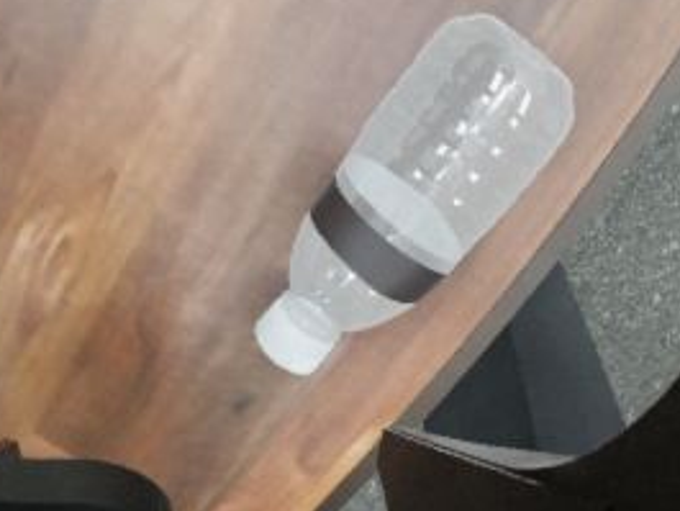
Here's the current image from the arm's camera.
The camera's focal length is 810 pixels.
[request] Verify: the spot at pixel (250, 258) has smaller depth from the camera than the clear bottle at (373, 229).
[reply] no
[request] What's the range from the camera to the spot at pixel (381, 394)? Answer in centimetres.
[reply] roughly 39.7 centimetres
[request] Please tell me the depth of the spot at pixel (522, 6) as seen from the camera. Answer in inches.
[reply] roughly 12.4 inches
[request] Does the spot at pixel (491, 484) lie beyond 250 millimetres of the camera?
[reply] no
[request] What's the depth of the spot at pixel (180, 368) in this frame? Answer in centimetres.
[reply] roughly 39.7 centimetres
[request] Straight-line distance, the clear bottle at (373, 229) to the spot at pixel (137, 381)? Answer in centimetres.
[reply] roughly 17.0 centimetres
